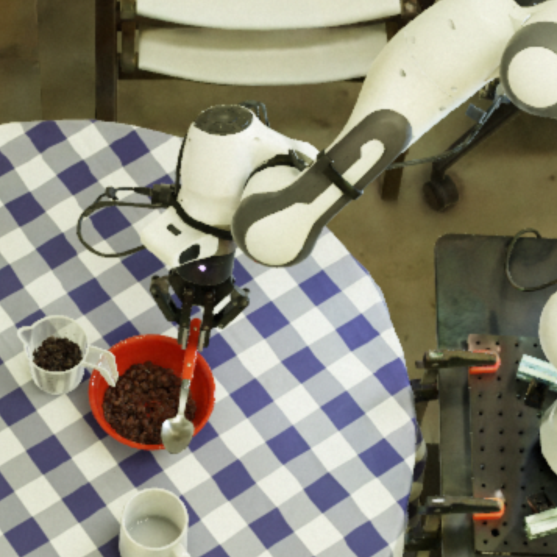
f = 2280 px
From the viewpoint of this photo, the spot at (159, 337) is 2.97 meters away.
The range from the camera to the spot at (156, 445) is 2.90 meters.
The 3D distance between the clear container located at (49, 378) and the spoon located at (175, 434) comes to 0.18 meters.
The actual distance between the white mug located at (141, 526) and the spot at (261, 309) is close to 0.35 meters.
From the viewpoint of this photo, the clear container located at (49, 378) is 2.92 meters away.
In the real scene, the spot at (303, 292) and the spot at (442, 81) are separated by 0.59 meters, point to point.
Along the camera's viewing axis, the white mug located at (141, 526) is 2.90 meters out.
